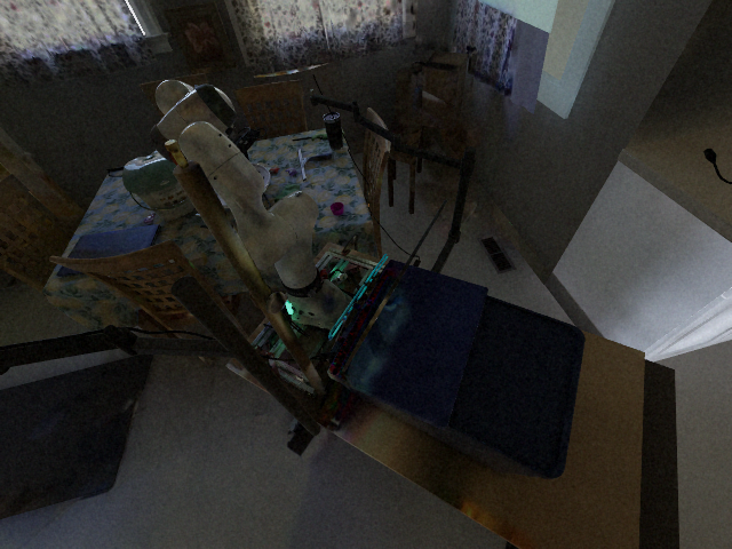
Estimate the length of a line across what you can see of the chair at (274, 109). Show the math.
Real size ≈ 37.6 cm
Endpoints: (244, 115), (303, 105)
Size in the image = sqrt((303 - 244)^2 + (115 - 105)^2) = 60 px
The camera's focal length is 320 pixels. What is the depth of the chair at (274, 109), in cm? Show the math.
Depth = focal length * real size / size in the image = 320 * 37.6 / 60 = 200.5 cm
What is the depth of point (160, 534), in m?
1.375
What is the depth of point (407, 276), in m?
0.884
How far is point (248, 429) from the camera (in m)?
1.610
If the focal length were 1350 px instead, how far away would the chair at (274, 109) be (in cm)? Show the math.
Depth = focal length * real size / size in the image = 1350 * 37.6 / 60 = 846.0 cm
